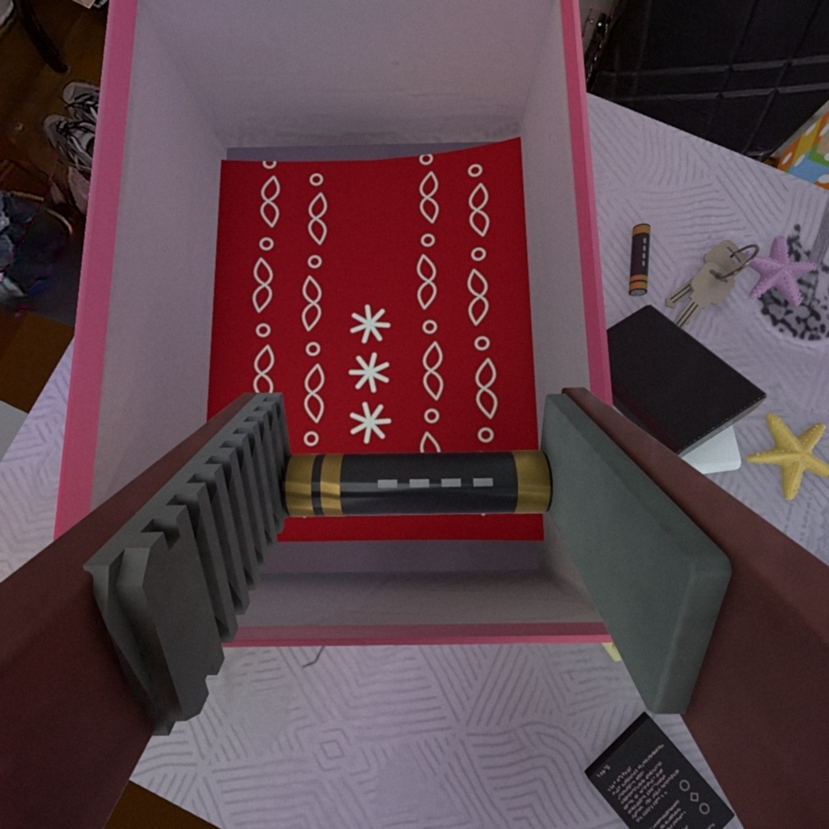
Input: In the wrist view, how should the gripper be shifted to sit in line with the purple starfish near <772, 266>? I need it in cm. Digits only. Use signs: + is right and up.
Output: (22.0, 1.7)
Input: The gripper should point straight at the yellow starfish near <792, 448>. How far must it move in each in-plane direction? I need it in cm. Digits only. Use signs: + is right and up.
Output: (21.8, -7.8)
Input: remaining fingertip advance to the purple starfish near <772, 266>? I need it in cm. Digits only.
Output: 21.0
